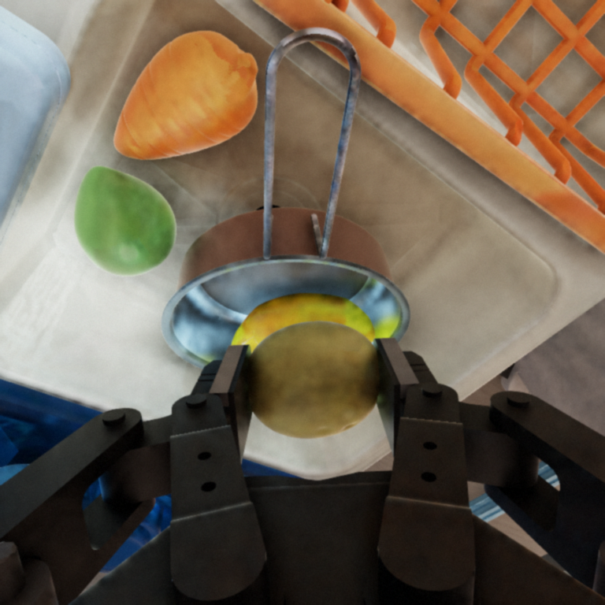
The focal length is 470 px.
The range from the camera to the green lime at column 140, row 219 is 16.2 cm.
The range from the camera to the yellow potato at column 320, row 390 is 13.9 cm.
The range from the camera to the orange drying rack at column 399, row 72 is 10.0 cm.
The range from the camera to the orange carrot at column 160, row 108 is 14.4 cm.
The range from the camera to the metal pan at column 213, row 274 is 15.4 cm.
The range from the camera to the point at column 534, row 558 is 6.9 cm.
